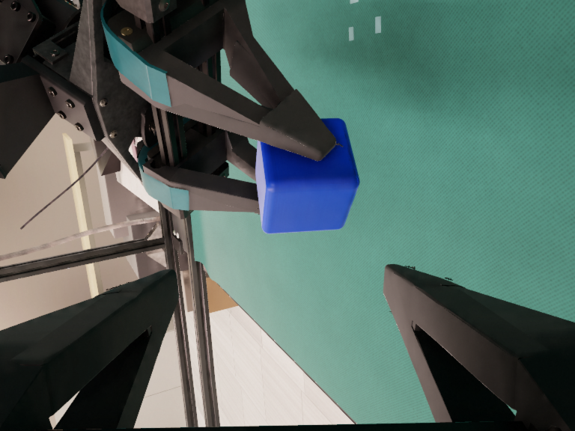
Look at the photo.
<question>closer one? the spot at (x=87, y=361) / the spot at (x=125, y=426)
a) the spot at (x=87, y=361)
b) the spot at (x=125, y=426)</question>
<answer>a)</answer>
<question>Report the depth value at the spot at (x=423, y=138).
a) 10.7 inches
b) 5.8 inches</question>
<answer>a)</answer>
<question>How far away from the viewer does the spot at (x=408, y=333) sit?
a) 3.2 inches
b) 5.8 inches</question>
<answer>b)</answer>
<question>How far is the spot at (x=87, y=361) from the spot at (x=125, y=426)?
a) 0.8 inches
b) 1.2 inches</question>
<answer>b)</answer>
